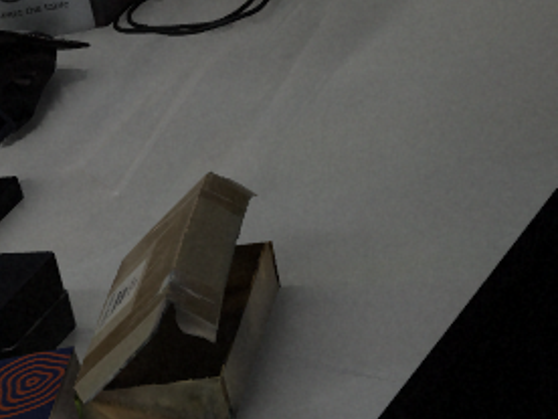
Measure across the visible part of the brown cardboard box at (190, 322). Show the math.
Real span ~ 13.6 cm
Endpoints: (107, 294), (260, 346)
Apparent span = sqrt((260 - 107)**2 + (346 - 294)**2) = 162 px
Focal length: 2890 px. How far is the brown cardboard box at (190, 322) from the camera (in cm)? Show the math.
Distance = focal length * real span / apparent span = 2890 * 13.6 / 162 = 242.6 cm
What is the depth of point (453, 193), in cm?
254.7
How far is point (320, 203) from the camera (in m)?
2.60
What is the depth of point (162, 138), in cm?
286.4
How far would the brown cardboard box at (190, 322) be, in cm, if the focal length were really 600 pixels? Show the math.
Distance = focal length * real span / apparent span = 600 * 13.6 / 162 = 50.4 cm
